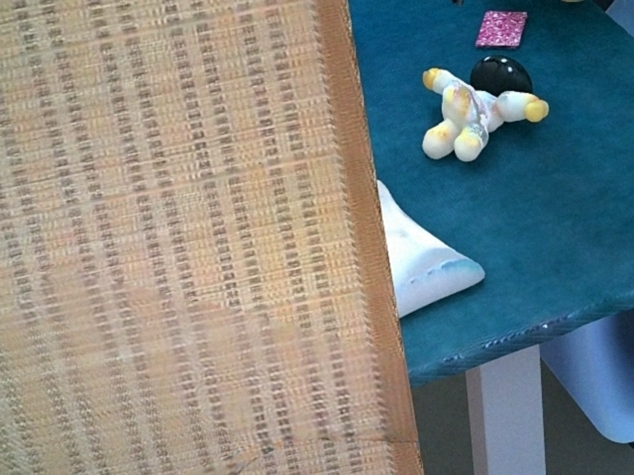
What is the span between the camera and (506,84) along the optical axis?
2276 mm

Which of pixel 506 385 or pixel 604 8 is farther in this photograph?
pixel 604 8

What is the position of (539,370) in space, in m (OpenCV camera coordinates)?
(0.269, 0.161, 2.204)

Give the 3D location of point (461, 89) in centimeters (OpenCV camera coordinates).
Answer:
(17.8, -18.3, 224.8)

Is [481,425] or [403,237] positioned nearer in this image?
[403,237]

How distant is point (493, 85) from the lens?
7.489 ft

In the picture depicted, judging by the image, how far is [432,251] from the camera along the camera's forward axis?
6.742 feet

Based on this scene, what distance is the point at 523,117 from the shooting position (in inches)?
88.59

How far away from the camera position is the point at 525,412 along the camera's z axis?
2234mm

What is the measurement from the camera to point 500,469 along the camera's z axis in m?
2.27

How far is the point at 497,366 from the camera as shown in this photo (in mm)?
2173

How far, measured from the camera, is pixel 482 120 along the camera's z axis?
225.0cm

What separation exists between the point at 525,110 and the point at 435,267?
0.30 metres

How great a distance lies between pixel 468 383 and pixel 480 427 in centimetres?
5.7

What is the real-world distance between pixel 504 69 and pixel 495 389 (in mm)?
403

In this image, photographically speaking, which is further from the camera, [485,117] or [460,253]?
[485,117]

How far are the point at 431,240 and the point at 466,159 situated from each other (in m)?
0.19
